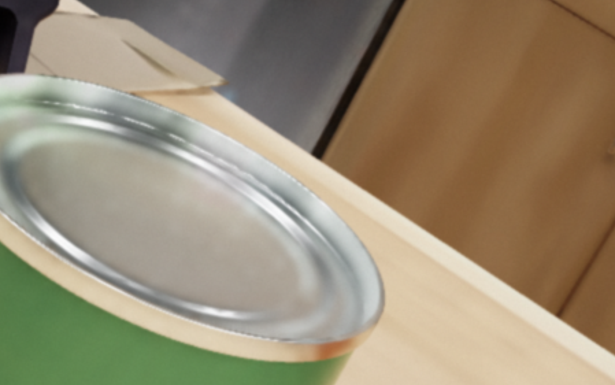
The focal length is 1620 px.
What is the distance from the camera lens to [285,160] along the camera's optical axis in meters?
0.480

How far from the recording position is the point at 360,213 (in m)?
0.471

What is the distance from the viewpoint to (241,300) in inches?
8.31

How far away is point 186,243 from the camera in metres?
0.219

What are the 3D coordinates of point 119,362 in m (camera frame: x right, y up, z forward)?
(-0.023, -0.020, 0.195)

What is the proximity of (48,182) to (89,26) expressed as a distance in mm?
289

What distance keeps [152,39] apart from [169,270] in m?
0.311

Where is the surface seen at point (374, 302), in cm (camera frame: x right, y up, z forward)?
(0.9, -1.5, 22.4)

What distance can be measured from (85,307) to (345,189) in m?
0.292

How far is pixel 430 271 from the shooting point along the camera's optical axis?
456 mm

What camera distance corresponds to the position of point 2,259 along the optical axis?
0.196m

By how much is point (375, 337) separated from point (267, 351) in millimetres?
205

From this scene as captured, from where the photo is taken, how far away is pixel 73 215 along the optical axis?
0.210 metres

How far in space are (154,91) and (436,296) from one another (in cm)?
10.5

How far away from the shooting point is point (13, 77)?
0.765ft

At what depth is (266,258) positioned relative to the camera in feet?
0.743

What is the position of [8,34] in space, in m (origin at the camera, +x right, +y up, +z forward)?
(-0.058, 0.030, 0.311)
